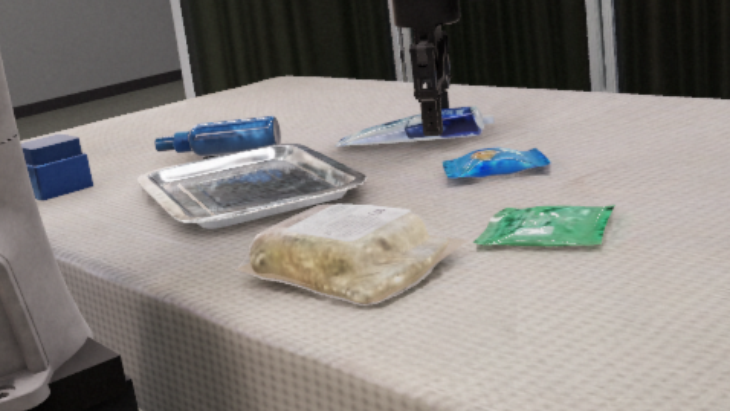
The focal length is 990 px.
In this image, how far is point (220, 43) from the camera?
2.014 meters

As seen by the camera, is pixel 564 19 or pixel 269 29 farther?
pixel 269 29

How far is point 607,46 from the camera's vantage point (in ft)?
5.299

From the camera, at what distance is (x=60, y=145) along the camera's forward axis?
3.670 feet

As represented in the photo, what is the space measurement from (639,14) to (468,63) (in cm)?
40.7

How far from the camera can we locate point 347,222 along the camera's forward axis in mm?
735

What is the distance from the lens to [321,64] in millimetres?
2036

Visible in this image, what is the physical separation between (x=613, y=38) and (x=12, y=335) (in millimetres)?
1241

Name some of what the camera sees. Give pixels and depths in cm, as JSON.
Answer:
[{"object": "packaged food", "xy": [306, 254], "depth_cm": 71.3}, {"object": "green flat packet", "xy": [541, 231], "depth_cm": 75.4}, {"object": "steel tray", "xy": [261, 190], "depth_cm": 101.9}, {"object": "blue small snack bag", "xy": [494, 165], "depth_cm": 95.2}]

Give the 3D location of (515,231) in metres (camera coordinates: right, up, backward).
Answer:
(0.116, -0.020, -0.764)

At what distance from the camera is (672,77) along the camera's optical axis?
5.118ft

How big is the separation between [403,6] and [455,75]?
0.868 m

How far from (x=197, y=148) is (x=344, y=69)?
0.877 metres

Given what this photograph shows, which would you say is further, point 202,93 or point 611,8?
point 202,93

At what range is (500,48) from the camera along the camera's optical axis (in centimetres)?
181.7

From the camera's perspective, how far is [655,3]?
5.062ft

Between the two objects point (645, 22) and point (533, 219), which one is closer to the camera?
point (533, 219)

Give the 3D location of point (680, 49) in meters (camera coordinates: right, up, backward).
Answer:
(0.492, 0.243, -1.538)
